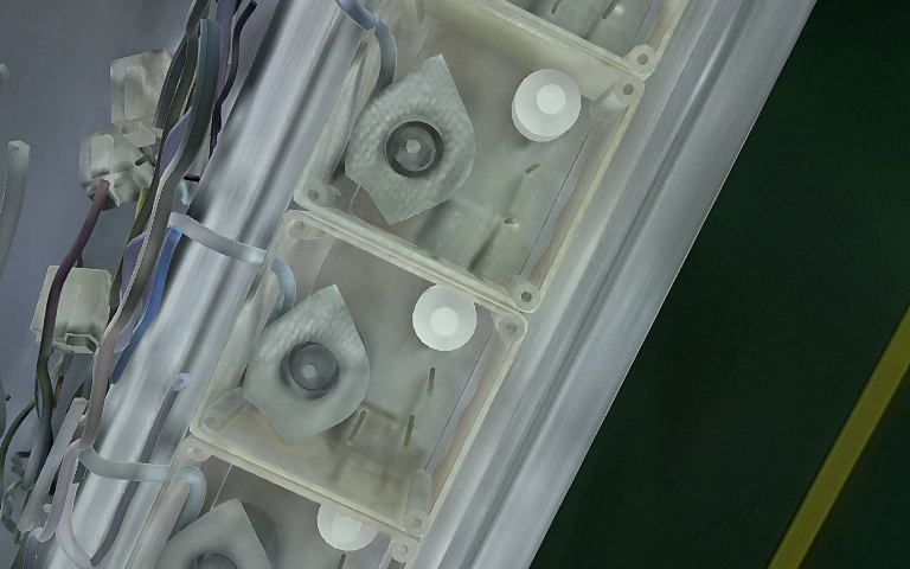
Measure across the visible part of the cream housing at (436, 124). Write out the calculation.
True span ≈ 5.3 cm
Opposite edges: (343, 80), (592, 198)
Span in the image = √((592 - 343)² + (198 - 80)²) = 276 px
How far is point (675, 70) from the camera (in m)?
0.143
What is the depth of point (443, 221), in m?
0.147
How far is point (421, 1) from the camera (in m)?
0.128
